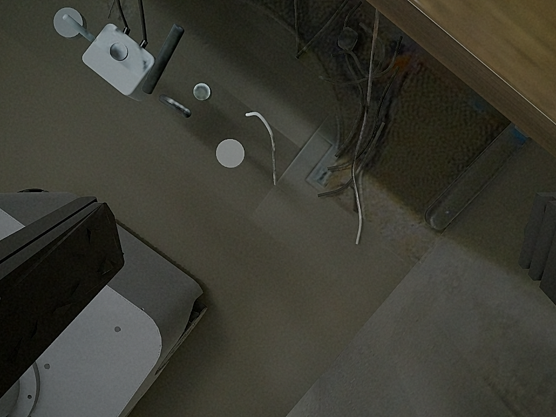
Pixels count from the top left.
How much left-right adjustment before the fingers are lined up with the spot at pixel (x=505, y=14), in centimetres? 7.5 cm to the right
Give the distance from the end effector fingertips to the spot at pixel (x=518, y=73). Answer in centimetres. about 12.6 cm
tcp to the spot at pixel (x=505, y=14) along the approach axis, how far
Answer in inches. about 4.0 in
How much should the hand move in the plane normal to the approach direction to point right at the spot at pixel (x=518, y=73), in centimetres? 8.1 cm to the right; 2.4 cm up
